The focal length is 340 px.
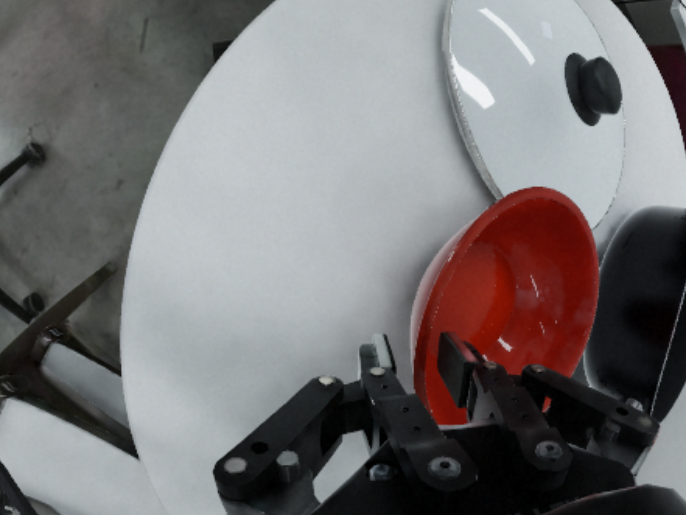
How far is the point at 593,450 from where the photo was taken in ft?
0.24

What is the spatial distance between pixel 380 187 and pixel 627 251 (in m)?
0.25

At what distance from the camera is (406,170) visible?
191mm

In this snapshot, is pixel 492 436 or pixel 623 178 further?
pixel 623 178

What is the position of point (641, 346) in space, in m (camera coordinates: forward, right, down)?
(0.207, 0.254, 0.073)

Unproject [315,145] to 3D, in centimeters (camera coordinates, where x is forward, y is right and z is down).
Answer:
(17.1, -1.4, -5.8)

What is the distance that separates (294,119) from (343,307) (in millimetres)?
105

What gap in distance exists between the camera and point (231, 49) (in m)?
0.15

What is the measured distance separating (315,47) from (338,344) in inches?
6.58

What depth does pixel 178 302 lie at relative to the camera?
15.9 cm

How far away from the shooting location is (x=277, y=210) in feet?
0.56

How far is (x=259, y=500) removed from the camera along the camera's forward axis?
64 mm

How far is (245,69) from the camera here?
151 millimetres

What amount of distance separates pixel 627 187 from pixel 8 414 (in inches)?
29.33

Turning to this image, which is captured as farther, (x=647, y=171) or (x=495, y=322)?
(x=647, y=171)

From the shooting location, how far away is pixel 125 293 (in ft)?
0.49

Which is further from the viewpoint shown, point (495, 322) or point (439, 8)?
point (495, 322)
